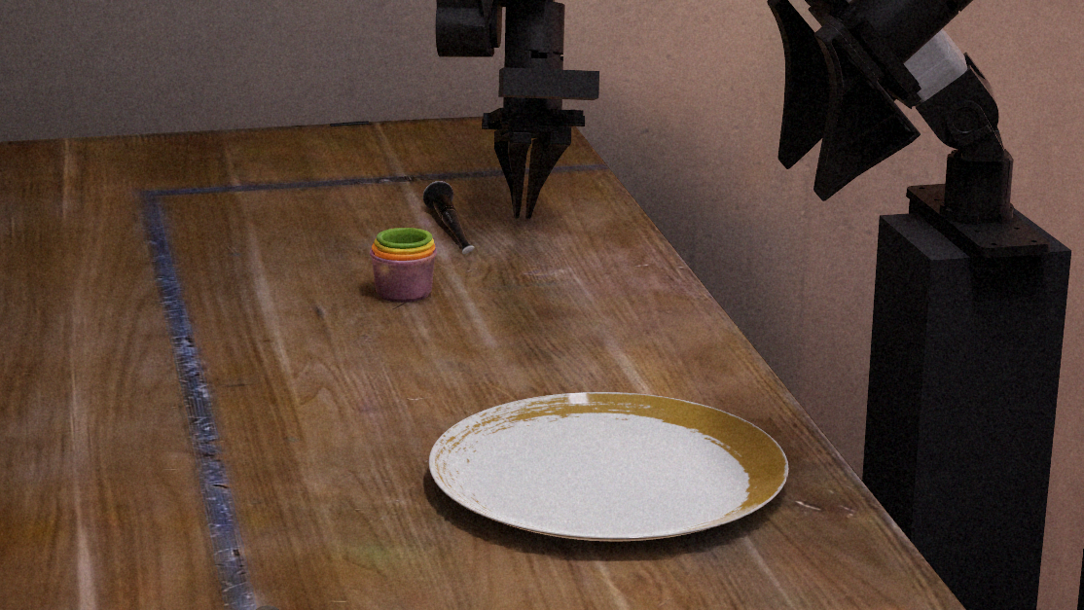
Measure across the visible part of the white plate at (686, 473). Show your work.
True span ≈ 26.2 cm
Edge pixels: (429, 466), (787, 466)
Apparent span = 787 - 429 = 358 px
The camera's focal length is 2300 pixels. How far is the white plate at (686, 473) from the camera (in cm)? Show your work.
Depth = focal length * true span / apparent span = 2300 * 26.2 / 358 = 168.3 cm
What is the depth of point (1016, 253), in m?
2.139
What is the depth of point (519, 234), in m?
2.230
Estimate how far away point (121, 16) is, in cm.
252.7
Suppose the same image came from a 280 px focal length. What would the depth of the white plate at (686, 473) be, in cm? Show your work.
Depth = focal length * true span / apparent span = 280 * 26.2 / 358 = 20.5 cm
